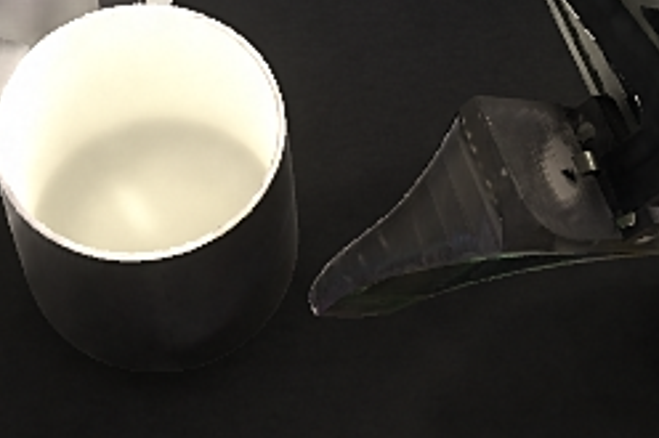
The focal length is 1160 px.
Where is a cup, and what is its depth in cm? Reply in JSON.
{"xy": [189, 149], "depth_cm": 41.4}
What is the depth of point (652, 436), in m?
0.37
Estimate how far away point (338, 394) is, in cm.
38.1
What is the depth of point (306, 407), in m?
0.38
